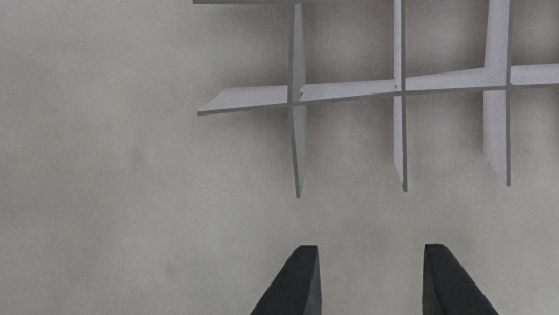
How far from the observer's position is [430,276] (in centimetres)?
9.5

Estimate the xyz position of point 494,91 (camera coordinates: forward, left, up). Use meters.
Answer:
(0.138, -0.043, 0.013)

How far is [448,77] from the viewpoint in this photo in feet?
0.473

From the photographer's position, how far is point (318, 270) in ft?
0.351

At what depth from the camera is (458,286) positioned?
89 mm

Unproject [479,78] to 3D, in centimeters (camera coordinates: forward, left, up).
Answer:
(13.8, -3.9, 1.6)

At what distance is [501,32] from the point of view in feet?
0.429

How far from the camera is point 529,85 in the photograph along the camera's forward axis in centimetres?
12.5

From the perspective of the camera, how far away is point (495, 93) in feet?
0.450

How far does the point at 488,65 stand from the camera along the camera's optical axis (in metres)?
0.147

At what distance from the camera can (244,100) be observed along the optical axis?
0.462ft

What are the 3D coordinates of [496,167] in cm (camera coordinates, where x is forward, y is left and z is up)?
(13.9, -4.3, -0.2)
